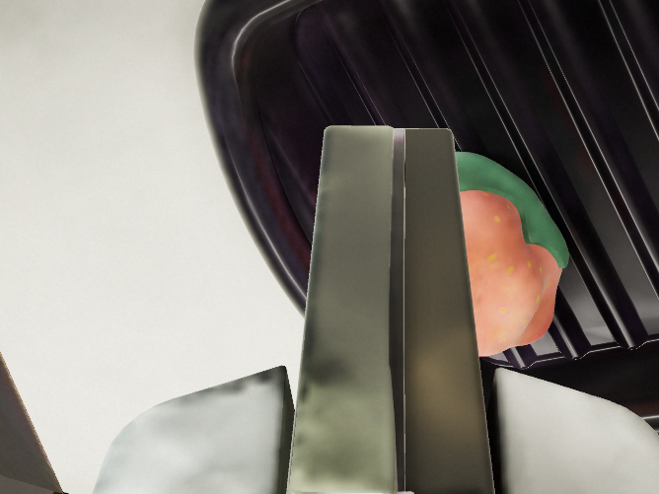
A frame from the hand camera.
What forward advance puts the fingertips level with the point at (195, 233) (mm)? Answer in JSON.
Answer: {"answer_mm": 158}
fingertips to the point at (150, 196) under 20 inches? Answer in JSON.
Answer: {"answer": true}
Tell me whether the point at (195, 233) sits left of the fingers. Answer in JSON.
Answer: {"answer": true}
